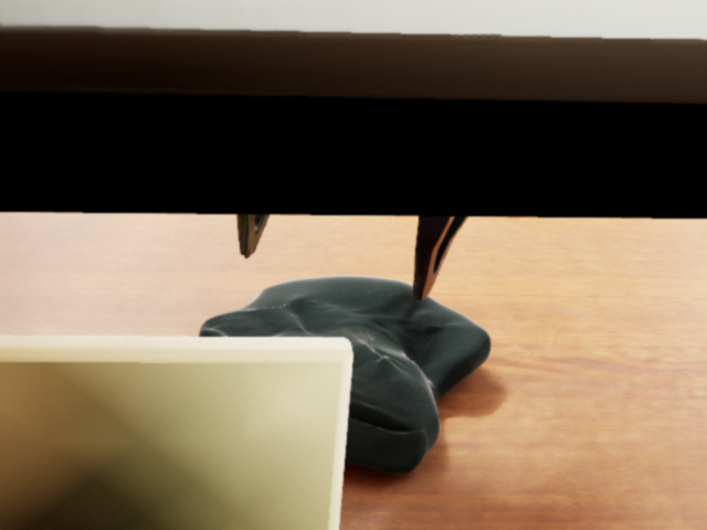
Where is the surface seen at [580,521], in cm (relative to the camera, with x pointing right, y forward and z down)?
(11.5, 95.5, 13.0)

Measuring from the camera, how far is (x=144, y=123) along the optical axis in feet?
1.429

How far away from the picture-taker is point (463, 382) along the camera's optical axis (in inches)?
41.91

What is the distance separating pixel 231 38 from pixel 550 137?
0.083 meters

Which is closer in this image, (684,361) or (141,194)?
(141,194)

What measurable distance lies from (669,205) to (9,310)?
699 mm

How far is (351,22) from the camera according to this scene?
0.479m

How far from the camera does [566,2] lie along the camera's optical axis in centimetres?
50.2

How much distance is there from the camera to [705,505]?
0.975m

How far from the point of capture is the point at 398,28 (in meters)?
0.478

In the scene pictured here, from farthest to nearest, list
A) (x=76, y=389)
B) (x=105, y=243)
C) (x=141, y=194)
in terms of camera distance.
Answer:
(x=105, y=243) → (x=76, y=389) → (x=141, y=194)

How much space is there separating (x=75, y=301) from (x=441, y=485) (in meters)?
0.269

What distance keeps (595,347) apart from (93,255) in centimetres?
31.4

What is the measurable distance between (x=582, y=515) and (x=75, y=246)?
0.387 metres

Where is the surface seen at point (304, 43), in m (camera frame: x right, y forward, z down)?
(-0.012, 0.465, -0.055)

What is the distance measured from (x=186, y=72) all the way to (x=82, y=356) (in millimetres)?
156

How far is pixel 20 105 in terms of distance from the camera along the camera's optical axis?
0.430 metres

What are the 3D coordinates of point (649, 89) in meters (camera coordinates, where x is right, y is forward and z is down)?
(0.071, 0.453, -0.042)

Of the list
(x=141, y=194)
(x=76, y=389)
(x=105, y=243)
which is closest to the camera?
(x=141, y=194)

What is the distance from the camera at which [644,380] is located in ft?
3.542

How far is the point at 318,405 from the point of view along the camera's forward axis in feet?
1.947

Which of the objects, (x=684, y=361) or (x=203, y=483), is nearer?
(x=203, y=483)

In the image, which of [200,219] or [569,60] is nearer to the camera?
[569,60]
